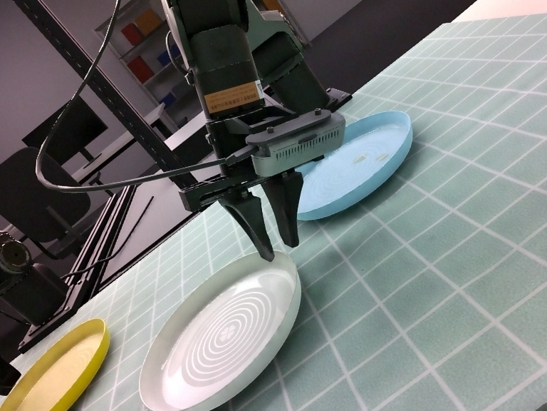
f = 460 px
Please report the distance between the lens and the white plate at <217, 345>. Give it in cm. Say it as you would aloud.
forty-three centimetres
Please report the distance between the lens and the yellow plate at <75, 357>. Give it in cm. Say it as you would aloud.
sixty-three centimetres
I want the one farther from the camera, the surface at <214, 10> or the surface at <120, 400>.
the surface at <120, 400>
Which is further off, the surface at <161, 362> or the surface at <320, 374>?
the surface at <161, 362>
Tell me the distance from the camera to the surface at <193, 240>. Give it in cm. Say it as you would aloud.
seventy-two centimetres
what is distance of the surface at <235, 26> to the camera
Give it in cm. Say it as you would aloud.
thirty-eight centimetres
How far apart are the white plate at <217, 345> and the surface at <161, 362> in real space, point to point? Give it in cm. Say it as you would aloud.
seven centimetres
